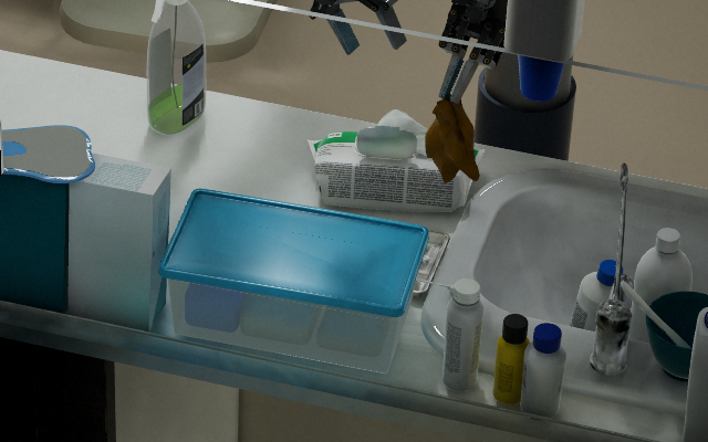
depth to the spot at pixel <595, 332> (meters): 3.78
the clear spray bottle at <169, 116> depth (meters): 4.17
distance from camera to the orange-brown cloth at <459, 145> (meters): 3.81
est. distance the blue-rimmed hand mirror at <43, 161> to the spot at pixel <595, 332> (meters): 0.78
